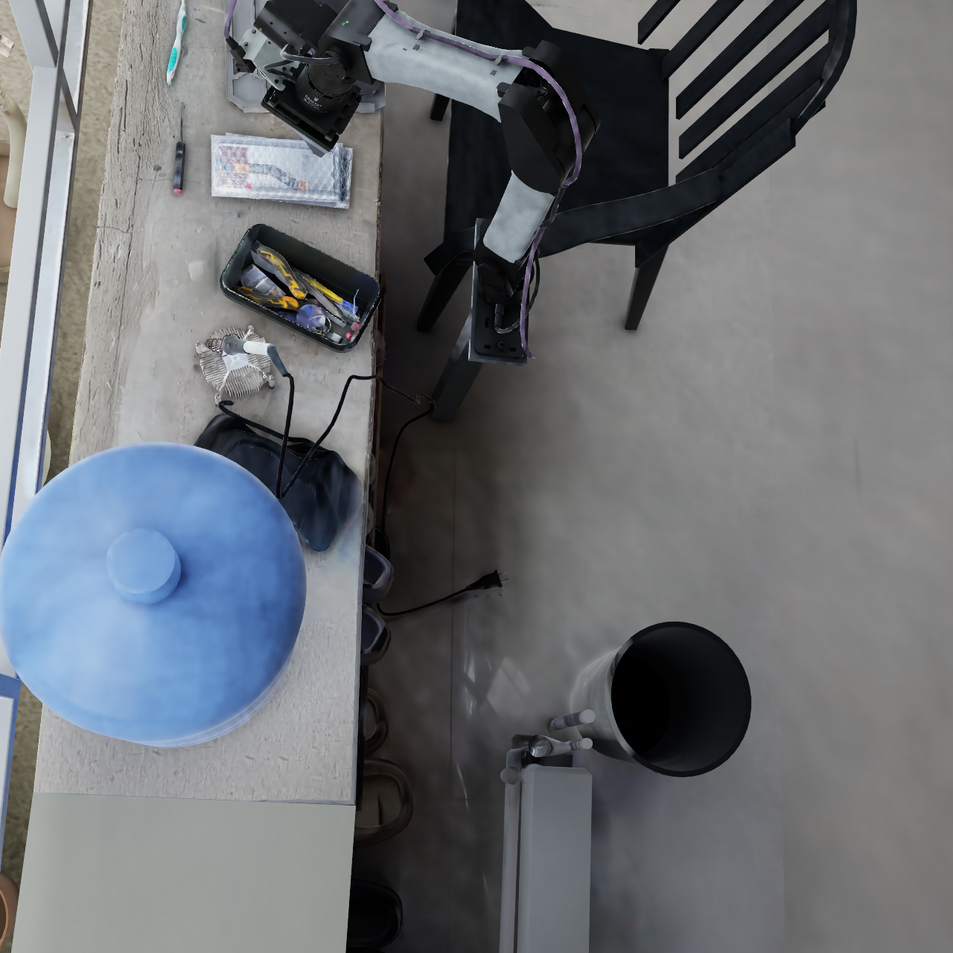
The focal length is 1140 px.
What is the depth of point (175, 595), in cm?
100.5
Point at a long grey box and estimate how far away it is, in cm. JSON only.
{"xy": [547, 804], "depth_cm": 166.0}
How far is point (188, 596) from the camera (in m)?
1.011
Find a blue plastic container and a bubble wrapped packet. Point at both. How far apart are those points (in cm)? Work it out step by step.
Blue plastic container: pixel (163, 533), depth ≈ 101.7 cm
Bubble wrapped packet: pixel (285, 169), depth ≈ 155.5 cm
Difference in the image plane ≈ 47.1 cm
Depth difference = 155.5 − 101.7 = 53.8 cm
Straight-line distance = √(difference in the image plane² + depth difference²) = √(47.1² + 53.8²) = 71.5 cm
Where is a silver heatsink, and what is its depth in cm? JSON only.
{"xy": [236, 374], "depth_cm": 145.7}
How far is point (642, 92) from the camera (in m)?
1.947
